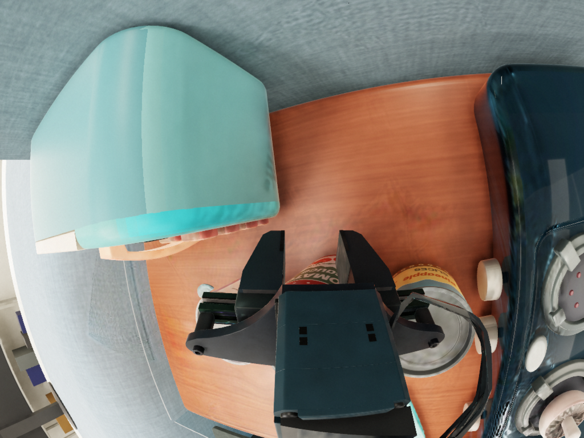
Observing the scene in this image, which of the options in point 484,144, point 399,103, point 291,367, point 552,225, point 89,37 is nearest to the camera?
point 291,367

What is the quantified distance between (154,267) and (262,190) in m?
0.219

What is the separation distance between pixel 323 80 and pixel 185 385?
1.366 ft

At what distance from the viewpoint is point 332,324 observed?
0.059m

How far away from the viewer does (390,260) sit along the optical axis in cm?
19.2

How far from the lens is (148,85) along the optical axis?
3.71 inches

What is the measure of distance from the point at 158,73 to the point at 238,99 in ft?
0.198

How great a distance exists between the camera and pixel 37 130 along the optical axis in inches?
5.38

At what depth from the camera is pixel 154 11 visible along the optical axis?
0.283ft

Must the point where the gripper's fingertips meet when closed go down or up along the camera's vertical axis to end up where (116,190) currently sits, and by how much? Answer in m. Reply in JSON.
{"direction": "up", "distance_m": 0.026}

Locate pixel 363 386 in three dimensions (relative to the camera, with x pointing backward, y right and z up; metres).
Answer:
(-0.045, 0.014, -0.034)

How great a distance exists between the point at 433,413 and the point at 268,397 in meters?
0.178

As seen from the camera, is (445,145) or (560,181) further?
(445,145)

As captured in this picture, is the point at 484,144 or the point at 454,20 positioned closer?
the point at 454,20

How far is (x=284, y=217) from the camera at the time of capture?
0.224 meters

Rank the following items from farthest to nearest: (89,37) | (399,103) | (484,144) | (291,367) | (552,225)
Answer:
(399,103) > (484,144) > (552,225) > (89,37) > (291,367)

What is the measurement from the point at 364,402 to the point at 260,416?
30.6cm

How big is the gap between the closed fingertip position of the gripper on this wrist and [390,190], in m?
0.084

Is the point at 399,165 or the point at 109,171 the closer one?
the point at 109,171

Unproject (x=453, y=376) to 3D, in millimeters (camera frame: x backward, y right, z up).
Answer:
(-175, 142, -139)

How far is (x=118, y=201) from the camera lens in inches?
3.59

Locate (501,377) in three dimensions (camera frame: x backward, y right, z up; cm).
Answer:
(-12.3, 15.0, -11.4)

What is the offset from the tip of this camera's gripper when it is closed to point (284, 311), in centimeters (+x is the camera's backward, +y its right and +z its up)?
(8.2, -1.2, -0.8)

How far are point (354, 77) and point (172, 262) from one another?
0.888 ft

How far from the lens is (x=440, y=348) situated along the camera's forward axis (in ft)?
0.438

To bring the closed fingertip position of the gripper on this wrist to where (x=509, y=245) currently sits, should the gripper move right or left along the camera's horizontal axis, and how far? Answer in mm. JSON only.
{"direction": "right", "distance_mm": 125}

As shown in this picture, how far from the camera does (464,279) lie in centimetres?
17.0
